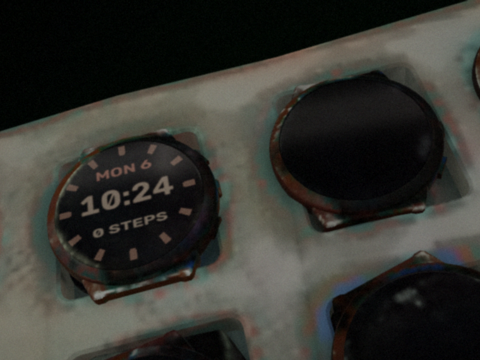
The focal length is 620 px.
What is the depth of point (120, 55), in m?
0.31
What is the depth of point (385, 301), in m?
0.16
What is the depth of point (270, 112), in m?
0.21
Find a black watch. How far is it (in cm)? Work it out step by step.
Pixel: (110, 242)
Edge pixels: (48, 238), (221, 192)
Size in the image = sqrt((221 - 48)^2 + (238 - 192)^2) = 179 px
Real size ≈ 5.4 cm
Distance from the camera = focal length * real size / size in the image = 620 * 5.4 / 179 = 18.7 cm
